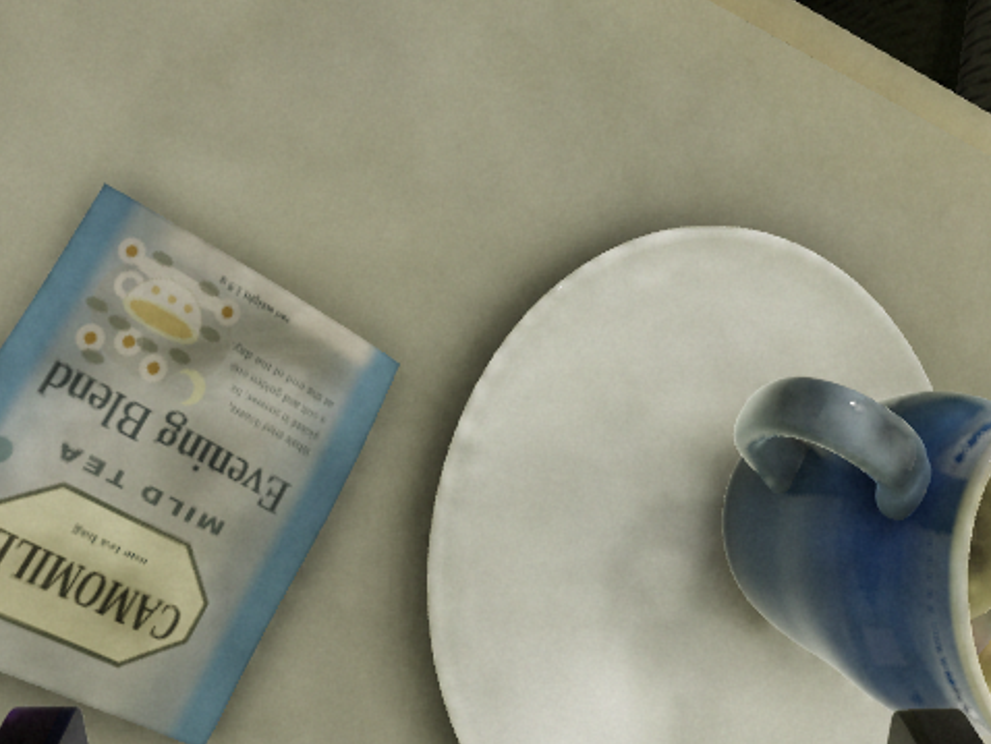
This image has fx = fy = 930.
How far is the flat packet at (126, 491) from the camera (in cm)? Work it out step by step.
True size ≈ 7.7 cm
Edge pixels: (18, 677), (256, 271)
Apparent size = √((256 − 18)² + (677 − 271)²) = 471 px
Depth = focal length × true size ÷ apparent size = 930 × 7.7 ÷ 471 = 15.2 cm
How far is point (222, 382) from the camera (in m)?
0.167
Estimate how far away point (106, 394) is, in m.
0.160
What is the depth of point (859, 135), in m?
0.249
